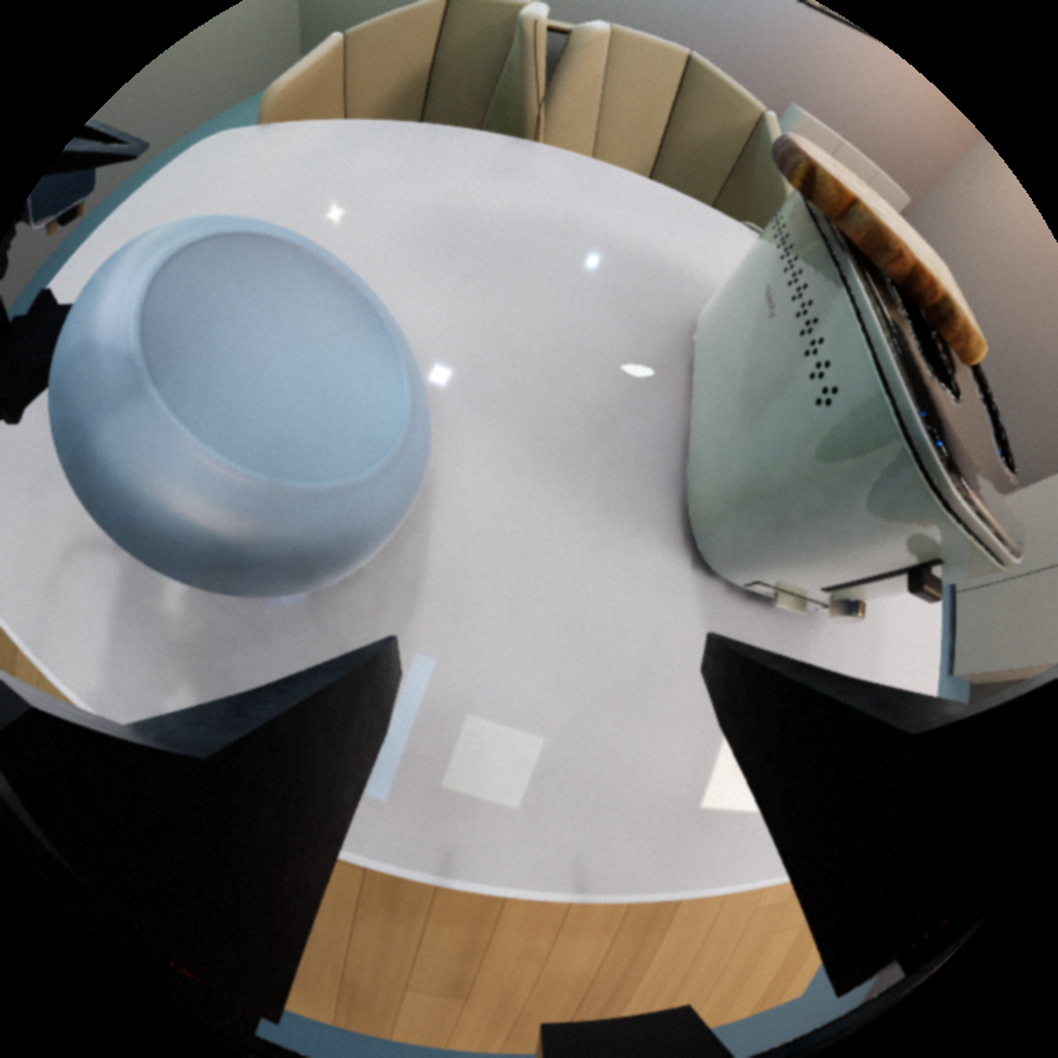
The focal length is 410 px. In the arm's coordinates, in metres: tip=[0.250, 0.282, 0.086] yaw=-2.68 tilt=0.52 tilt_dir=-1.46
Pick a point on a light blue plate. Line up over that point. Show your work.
Light blue plate: pixel (174, 371)
Going straight down, the gripper lands at: (490, 651)
Offset right in the image ≈ -0.125 m
Offset up in the image ≈ 0.083 m
Image right, in the arm's axes = (cos(yaw), sin(yaw)) = (cos(-2.68), sin(-2.68)) = (-0.895, -0.445)
Image up, in the arm's axes = (-sin(yaw), cos(yaw)) = (0.445, -0.895)
Move = offset right × image right + offset up × image up = -0.125 × (-0.895, -0.445) + 0.083 × (0.445, -0.895) = (0.149, -0.019) m
Goal = tip + move = (0.250, 0.282) + (0.149, -0.019) = (0.399, 0.263) m
Distance to move = √(0.149² + (-0.019)²) = 0.150 m
Lined up already (within 0.02 m)? 0.150 ≥ 0.02, so no
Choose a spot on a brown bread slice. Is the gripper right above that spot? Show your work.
Brown bread slice: pixel (825, 175)
Going straight down, the gripper lands at: (490, 651)
Offset right in the image ≈ 0.121 m
Offset up in the image ≈ 0.188 m
Image right, in the arm's axes = (cos(yaw), sin(yaw)) = (cos(-2.68), sin(-2.68)) = (-0.895, -0.445)
Image up, in the arm's axes = (-sin(yaw), cos(yaw)) = (0.445, -0.895)
Move = offset right × image right + offset up × image up = 0.121 × (-0.895, -0.445) + 0.188 × (0.445, -0.895) = (-0.025, -0.222) m
Goal = tip + move = (0.250, 0.282) + (-0.025, -0.222) = (0.225, 0.060) m
Distance to move = √((-0.025)² + (-0.222)²) = 0.223 m
Lined up (within 0.02 m)? 0.223 ≥ 0.02, so no
